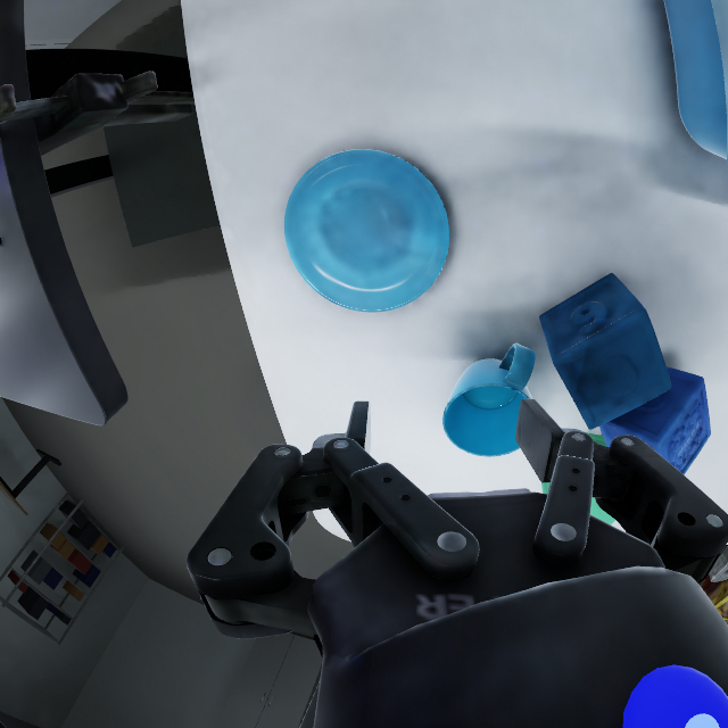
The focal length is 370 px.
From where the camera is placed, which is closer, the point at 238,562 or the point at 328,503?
the point at 238,562

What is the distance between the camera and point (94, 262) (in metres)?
1.272

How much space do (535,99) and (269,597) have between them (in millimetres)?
228

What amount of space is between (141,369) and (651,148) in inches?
73.55

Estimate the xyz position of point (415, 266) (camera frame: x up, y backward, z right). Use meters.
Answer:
(0.057, -0.210, 0.030)

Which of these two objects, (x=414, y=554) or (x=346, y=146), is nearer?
(x=414, y=554)

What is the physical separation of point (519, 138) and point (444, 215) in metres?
0.061

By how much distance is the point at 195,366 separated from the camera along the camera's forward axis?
4.667ft

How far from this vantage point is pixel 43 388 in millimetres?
220

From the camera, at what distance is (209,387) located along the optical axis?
57.64 inches

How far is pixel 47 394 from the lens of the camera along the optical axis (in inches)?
8.75

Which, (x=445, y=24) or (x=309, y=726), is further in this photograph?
(x=309, y=726)

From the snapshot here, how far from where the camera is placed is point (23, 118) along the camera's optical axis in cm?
11.1

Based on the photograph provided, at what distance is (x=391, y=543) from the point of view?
7.7 centimetres

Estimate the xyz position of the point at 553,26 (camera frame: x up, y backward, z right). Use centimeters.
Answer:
(17.2, -11.6, 9.7)

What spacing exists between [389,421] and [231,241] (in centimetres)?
17.8

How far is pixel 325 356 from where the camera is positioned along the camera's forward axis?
268 mm
